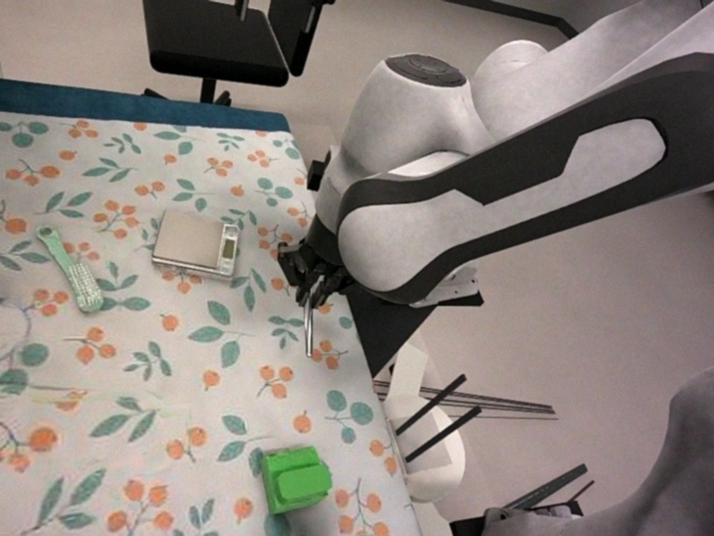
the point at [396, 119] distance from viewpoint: 38.8 centimeters
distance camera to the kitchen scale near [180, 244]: 69.9 centimeters
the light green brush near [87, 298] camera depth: 58.6 centimeters
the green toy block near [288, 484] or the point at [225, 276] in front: the green toy block near [288, 484]
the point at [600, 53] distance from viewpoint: 52.4 centimeters
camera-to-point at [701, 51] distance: 22.8 centimeters
